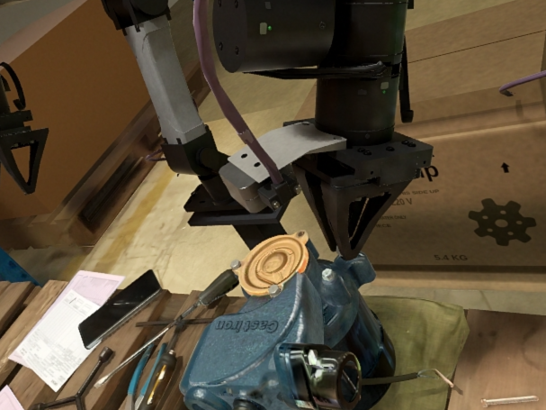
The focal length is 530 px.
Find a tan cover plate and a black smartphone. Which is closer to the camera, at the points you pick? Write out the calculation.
Tan cover plate: pixel (282, 249), depth ≈ 52.9 cm
Black smartphone: pixel (129, 305), depth ≈ 91.9 cm
Depths: 52.9 < 91.9
Closer: tan cover plate
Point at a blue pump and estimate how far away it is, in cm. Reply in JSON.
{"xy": [345, 362], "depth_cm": 40.1}
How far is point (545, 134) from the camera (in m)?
0.691
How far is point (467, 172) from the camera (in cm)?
78.4
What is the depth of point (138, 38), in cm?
79.7
